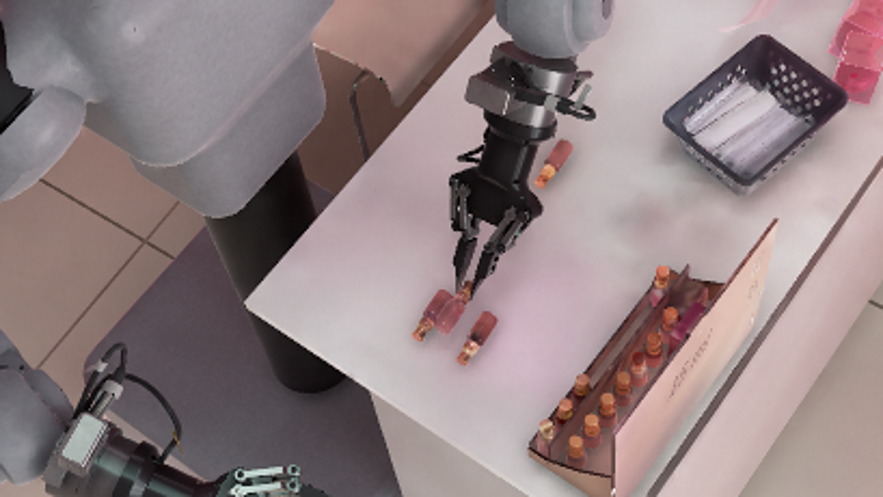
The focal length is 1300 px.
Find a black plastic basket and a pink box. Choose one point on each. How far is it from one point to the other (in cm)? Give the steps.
Black plastic basket: pixel (758, 70), depth ≈ 139.4 cm
Pink box: pixel (853, 70), depth ≈ 134.8 cm
Difference in the image plane ≈ 8.6 cm
Depth difference = 139.4 - 134.8 = 4.6 cm
Distance = sqrt(difference in the image plane^2 + depth difference^2) = sqrt(8.6^2 + 4.6^2) = 9.8 cm
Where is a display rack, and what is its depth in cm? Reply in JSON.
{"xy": [633, 433], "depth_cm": 108.7}
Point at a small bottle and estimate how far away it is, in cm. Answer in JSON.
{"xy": [447, 325], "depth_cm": 127.0}
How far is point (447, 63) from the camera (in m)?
2.442
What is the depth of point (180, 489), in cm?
105.9
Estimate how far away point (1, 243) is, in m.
2.367
